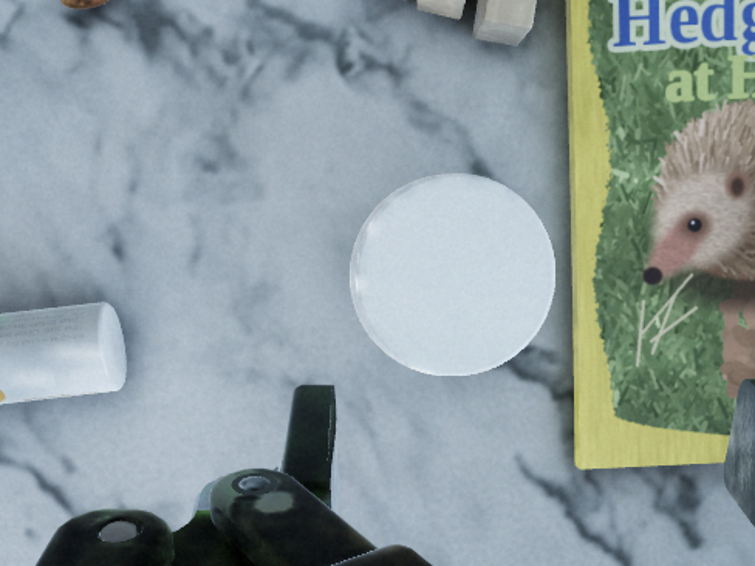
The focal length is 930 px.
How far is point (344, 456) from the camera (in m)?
0.32
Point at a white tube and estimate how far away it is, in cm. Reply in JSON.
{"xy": [92, 334], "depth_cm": 28.7}
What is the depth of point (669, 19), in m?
0.29
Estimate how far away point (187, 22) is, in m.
0.30
